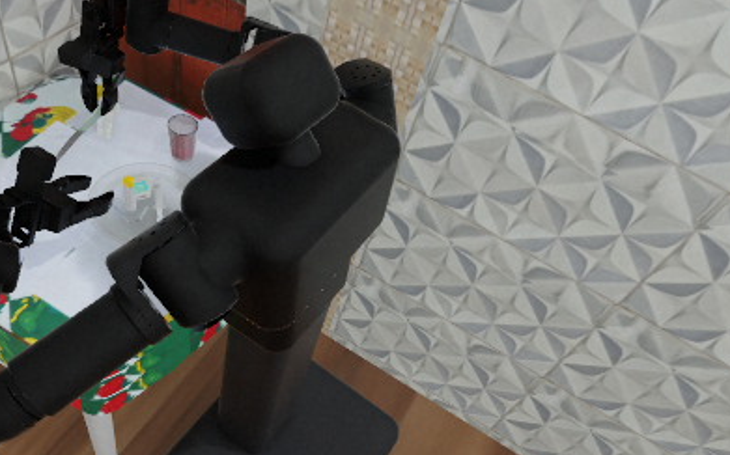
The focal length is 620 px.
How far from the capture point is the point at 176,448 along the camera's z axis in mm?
1524

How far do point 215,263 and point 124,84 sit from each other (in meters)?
0.998

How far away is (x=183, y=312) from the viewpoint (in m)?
0.773

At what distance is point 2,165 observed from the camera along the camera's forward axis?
1.345 m

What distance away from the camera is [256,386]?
1.258 meters

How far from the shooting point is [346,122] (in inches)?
37.20

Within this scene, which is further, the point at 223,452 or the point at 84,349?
the point at 223,452

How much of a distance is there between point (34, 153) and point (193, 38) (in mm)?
403

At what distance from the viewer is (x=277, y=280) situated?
0.821 metres

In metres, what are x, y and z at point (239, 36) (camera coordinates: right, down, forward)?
(-0.251, -0.383, 1.233)

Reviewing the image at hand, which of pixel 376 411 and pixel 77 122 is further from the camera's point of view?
pixel 376 411

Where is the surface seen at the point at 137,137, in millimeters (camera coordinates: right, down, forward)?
(-547, -217, 1480)

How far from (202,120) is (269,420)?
0.753 metres

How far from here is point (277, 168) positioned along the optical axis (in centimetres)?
85.8

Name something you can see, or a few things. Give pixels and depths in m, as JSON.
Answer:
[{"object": "clear cup", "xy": [183, 151], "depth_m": 1.427}]

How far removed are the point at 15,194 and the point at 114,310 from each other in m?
0.395

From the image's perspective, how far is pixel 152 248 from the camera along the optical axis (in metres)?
0.736

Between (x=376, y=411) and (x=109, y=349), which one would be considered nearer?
(x=109, y=349)
